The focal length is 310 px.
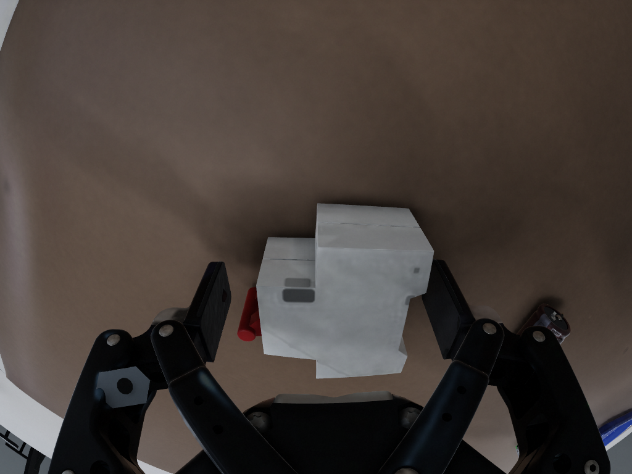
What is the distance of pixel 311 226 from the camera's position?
14.0 cm

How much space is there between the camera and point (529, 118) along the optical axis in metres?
0.112

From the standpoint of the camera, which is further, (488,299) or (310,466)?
(488,299)

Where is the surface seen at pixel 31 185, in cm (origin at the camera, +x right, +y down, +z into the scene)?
(-16.5, -3.0, 12.5)

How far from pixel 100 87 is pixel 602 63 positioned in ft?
0.800

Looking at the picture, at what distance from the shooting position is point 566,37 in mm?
89

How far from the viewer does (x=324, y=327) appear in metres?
0.121

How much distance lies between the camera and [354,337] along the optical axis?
0.409ft

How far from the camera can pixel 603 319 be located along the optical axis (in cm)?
18.7

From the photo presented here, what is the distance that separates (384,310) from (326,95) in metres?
0.086

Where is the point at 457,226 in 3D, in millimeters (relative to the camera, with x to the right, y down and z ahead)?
(69, -5, 140)

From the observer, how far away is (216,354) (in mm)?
187

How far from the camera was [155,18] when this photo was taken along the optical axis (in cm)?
9.2

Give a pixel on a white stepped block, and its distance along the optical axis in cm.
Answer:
[308,314], 11.8 cm

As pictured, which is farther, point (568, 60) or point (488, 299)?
point (488, 299)

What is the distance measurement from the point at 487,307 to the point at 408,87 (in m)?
0.089

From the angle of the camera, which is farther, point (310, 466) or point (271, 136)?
point (271, 136)

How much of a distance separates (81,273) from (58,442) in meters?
0.139
